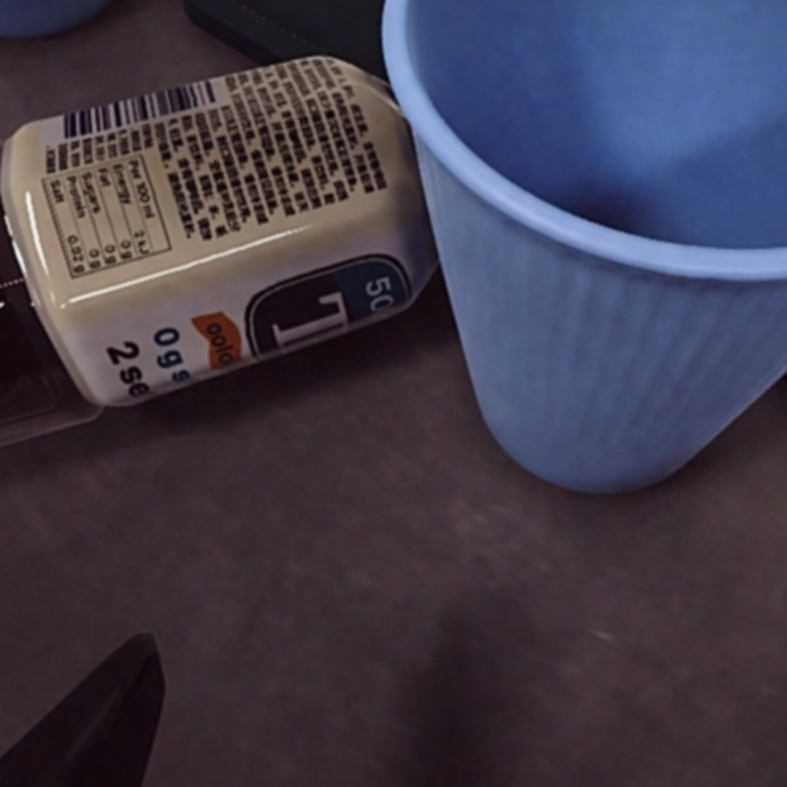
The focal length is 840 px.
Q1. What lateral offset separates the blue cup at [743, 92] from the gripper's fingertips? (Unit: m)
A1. About 0.051 meters to the right, I think.

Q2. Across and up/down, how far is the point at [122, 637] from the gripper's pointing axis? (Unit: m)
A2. You'd move 0.072 meters to the left and 0.048 meters down.

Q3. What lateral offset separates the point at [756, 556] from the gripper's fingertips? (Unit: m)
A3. About 0.062 meters to the right, I think.

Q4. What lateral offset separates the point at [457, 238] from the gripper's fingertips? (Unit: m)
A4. About 0.003 meters to the left, I think.

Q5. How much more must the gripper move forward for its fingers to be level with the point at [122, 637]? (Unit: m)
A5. That'd be 0.046 meters.

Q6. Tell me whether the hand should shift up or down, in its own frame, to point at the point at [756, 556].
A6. Go down.

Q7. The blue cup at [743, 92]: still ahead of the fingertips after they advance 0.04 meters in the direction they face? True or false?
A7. true

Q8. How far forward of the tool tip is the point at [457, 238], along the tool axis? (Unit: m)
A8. Approximately 0.034 meters.

